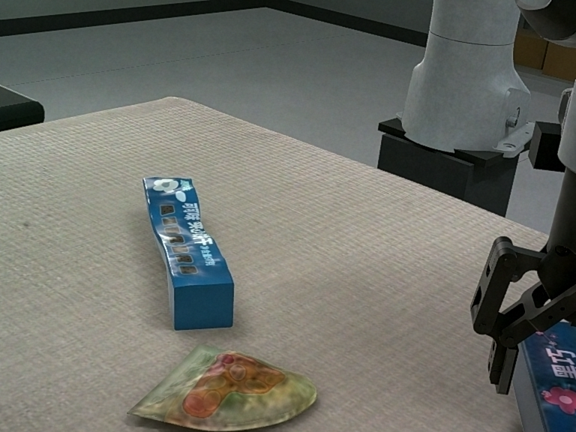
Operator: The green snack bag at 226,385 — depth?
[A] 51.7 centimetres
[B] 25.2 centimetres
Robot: [A]
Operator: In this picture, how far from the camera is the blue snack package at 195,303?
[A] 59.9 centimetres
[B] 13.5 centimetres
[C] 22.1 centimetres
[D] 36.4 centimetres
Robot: [A]
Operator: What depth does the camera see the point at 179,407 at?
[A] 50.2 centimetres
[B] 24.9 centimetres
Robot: [A]
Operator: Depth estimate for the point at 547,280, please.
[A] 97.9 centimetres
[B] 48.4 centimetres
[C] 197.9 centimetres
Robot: [B]
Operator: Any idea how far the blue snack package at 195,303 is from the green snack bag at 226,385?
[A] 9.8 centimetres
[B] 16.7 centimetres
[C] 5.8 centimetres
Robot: [A]
